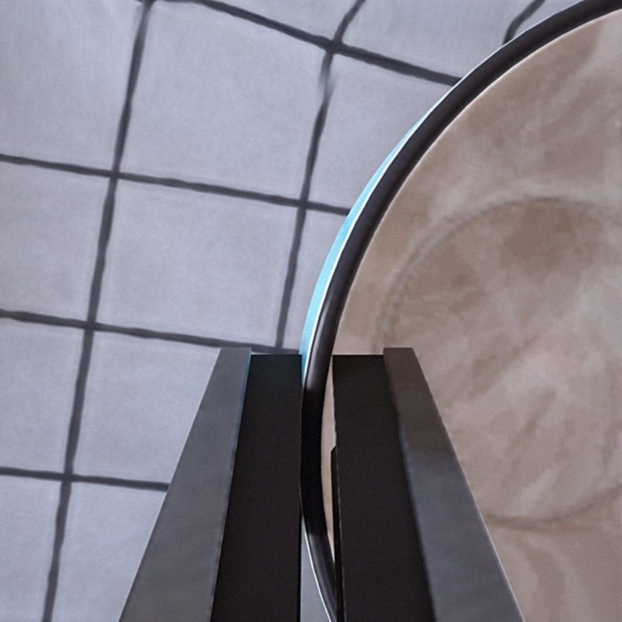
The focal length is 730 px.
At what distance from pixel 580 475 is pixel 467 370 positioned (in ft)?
0.133

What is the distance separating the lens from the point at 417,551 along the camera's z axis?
0.070 meters

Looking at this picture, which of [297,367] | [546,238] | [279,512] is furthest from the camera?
[546,238]

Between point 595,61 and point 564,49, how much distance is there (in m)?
0.016

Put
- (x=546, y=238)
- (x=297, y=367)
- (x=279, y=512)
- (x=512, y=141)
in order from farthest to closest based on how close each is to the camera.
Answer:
(x=546, y=238) → (x=512, y=141) → (x=297, y=367) → (x=279, y=512)

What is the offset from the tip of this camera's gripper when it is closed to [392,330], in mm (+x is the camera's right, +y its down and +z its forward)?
(18, -12, 56)

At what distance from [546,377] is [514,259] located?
0.098 ft

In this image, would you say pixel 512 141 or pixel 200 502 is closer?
pixel 200 502

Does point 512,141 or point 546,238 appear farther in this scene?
point 546,238

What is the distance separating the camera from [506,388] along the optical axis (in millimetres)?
172

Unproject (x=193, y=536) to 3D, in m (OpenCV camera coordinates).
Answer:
(-0.011, 0.022, 0.071)

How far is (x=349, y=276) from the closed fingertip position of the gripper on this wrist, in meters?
0.024

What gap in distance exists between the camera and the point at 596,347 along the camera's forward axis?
17.6cm

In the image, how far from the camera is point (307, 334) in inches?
4.16

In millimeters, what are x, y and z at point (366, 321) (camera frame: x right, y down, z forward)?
(12, 2, 156)

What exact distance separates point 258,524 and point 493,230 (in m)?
0.112

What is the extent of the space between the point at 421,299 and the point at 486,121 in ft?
0.146

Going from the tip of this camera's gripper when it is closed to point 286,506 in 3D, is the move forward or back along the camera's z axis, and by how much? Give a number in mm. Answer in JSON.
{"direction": "back", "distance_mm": 32}

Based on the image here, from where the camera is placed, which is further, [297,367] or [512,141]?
[512,141]

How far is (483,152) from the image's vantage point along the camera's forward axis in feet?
0.485

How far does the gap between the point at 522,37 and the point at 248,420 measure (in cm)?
6.3

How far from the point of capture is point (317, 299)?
4.08 inches

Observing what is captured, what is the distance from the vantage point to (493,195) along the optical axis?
16.4 centimetres

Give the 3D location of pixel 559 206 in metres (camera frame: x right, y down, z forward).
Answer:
(0.058, -0.024, 0.170)

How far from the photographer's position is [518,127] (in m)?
0.145

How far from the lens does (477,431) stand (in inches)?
6.76

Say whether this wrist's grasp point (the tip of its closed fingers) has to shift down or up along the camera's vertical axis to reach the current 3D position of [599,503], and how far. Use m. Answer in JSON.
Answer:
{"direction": "down", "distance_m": 0.031}
